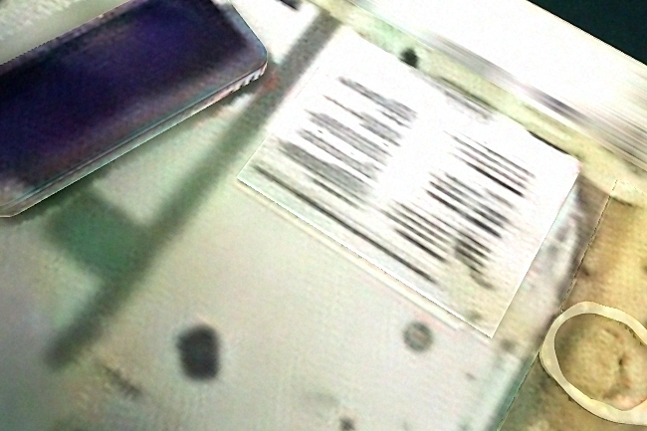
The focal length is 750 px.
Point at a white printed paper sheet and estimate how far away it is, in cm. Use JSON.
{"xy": [367, 188], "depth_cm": 29.6}
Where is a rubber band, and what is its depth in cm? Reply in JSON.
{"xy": [632, 416], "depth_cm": 26.4}
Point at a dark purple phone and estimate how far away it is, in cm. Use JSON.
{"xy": [109, 110], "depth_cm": 29.4}
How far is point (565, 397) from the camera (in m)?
0.27
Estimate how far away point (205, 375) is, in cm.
26.4
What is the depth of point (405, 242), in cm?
28.8
